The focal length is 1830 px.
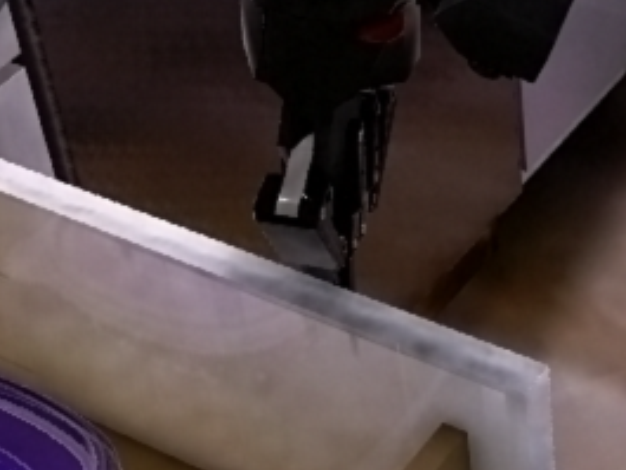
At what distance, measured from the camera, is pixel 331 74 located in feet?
2.374

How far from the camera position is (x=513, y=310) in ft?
6.645

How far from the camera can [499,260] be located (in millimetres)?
2092

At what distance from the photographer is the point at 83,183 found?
1.394 meters

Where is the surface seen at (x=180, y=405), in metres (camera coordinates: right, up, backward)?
(-0.063, -0.082, -0.888)

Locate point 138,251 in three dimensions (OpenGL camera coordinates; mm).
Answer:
(-78, -7, -828)

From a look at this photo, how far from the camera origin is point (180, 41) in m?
1.437

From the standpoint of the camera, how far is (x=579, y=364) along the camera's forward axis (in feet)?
6.387

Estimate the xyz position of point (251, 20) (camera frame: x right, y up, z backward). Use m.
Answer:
(-0.024, 0.086, -0.734)

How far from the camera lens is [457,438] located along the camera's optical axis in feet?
2.486

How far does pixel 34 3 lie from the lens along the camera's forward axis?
129.1cm

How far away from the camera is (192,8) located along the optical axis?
1436 millimetres
